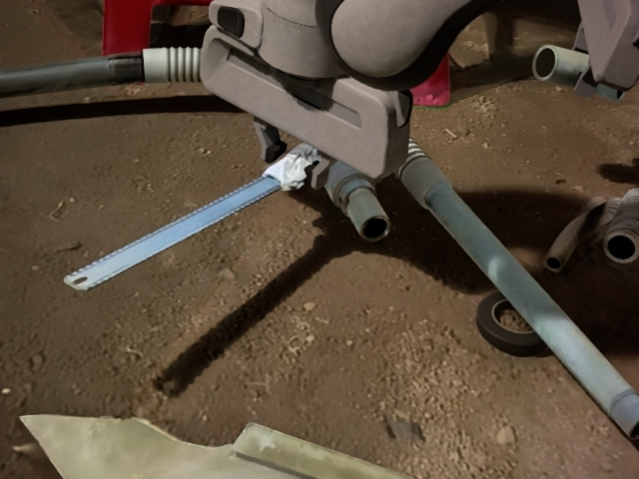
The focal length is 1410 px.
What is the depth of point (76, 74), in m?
1.41
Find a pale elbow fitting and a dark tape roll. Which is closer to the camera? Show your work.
Pale elbow fitting: pixel (552, 69), depth ~ 133.6 cm
Dark tape roll: pixel (527, 348), depth ~ 120.1 cm
Comparison: 120.1 < 133.6
Closer: dark tape roll
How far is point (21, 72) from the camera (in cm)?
140.7
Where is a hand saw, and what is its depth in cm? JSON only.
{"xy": [293, 174], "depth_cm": 120.0}
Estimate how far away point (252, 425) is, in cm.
107.4
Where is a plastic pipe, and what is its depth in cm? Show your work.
Pixel: (485, 243)
Endpoints: (509, 301), (534, 279)
Size in the image = sqrt((534 - 509)**2 + (301 - 279)**2) = 33 px
Real size ~ 2.9 cm
Depth = focal length * real size / size in the image = 1410 * 2.9 / 33 = 123.9 cm
